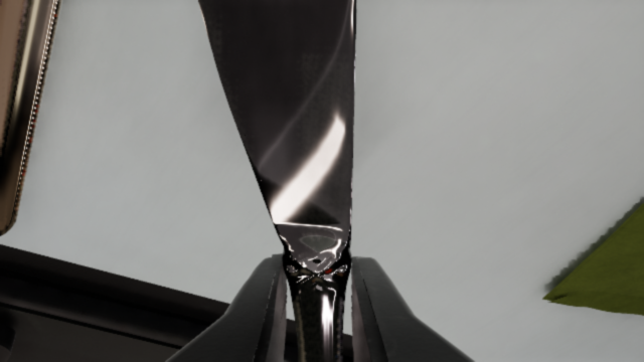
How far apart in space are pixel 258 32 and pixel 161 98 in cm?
14.4

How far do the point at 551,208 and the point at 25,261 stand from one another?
0.778 feet

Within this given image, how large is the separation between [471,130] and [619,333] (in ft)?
0.594

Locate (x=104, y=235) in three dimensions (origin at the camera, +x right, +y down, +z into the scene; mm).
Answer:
(-88, 22, 299)

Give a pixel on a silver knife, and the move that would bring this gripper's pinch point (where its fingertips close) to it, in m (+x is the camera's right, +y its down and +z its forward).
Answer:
(299, 145), offset (-0.003, -0.020, -0.028)

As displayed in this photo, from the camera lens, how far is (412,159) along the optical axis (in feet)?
0.866

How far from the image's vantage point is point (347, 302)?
343 mm

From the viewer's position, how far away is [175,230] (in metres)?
0.297

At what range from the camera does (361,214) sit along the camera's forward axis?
0.950 feet

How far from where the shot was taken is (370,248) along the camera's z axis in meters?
0.309

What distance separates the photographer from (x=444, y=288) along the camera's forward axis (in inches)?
13.17

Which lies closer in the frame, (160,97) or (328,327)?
(328,327)

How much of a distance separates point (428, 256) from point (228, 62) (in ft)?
0.730

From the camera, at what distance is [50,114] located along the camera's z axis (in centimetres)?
24.3

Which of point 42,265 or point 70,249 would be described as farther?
point 42,265

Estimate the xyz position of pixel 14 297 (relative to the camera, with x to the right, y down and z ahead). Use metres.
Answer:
(-0.141, 0.053, 0.340)

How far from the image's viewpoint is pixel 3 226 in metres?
0.262

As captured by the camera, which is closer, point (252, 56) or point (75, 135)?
point (252, 56)
